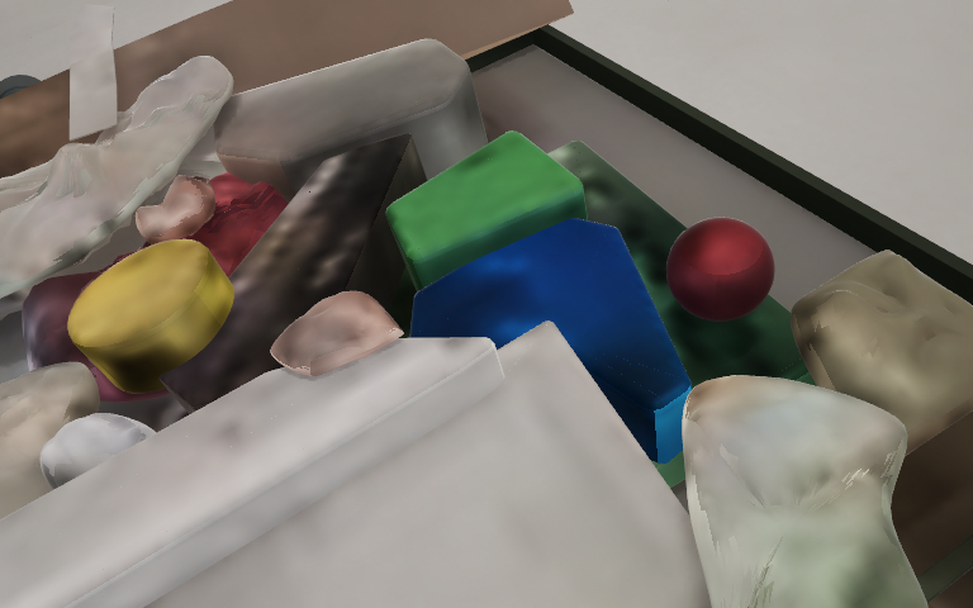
the yellow cylinder measured width = 0.042 m
longest side of the green block at (x=470, y=223) = 0.053 m
width of the red ball at (x=725, y=270) = 0.027 m
range the red ball at (x=725, y=270) to the green block at (x=470, y=223) = 0.069 m
distant one of the green block at (x=470, y=223), the white rectangular block at (x=357, y=407) = the green block
